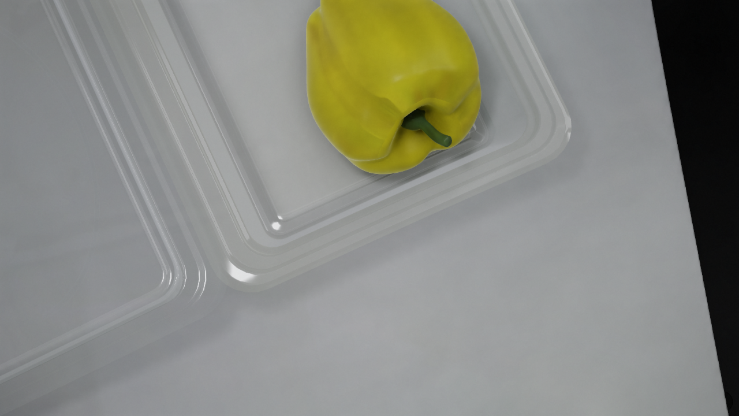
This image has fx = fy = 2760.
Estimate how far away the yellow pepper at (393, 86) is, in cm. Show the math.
Actual size ≈ 8.0 cm
Edge pixels: (306, 86), (480, 86)
Size in the image = 480 - 306 = 174 px
Depth = focal length * actual size / size in the image = 2760 * 8.0 / 174 = 126.9 cm
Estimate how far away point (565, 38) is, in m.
1.317
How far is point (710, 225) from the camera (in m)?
1.652
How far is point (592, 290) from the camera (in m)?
1.294
